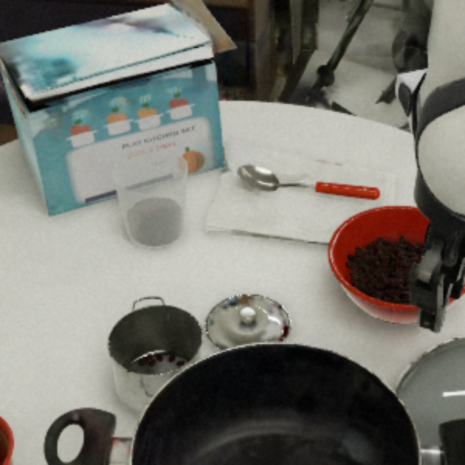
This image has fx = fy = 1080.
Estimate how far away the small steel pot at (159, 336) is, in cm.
105.8
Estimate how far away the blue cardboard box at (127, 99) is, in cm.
138.8
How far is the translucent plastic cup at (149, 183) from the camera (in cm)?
126.2
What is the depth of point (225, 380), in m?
1.01
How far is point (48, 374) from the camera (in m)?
1.11
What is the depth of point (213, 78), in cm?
128.8
